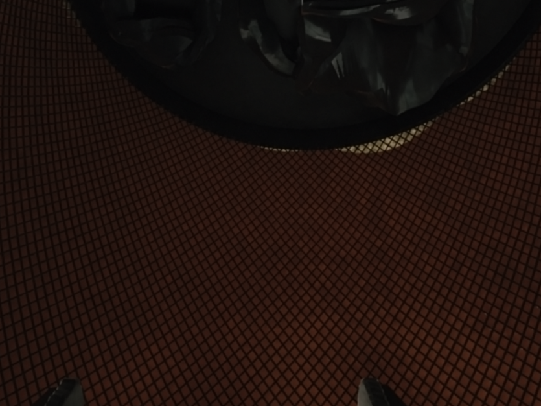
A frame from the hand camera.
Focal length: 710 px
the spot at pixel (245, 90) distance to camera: 29.1 cm
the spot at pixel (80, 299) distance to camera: 21.3 cm
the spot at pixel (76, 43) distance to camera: 25.5 cm
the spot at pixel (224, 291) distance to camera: 24.3 cm
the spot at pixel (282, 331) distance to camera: 23.6 cm
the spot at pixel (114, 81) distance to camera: 27.2 cm
